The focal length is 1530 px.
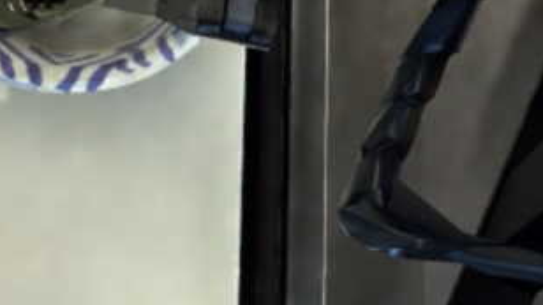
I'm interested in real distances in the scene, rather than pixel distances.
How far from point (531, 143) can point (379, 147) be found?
104.6 cm

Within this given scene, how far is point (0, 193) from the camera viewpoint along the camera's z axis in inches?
25.78

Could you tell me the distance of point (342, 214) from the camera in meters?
0.384

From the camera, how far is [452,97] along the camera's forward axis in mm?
1581

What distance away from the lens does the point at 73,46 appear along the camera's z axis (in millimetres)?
670

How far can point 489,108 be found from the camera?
158.1cm

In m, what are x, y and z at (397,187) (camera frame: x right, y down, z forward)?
(0.032, 0.009, 0.386)

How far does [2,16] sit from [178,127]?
0.090 m

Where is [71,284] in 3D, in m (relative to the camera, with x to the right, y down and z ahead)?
(-0.084, 0.056, 0.648)

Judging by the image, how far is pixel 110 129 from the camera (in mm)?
665

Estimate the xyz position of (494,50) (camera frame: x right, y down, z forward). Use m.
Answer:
(0.234, -0.107, 1.597)

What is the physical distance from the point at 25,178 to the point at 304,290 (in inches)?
5.56

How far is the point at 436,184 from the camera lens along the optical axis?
5.113 feet

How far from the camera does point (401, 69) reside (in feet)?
1.318

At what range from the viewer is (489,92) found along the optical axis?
1585 mm
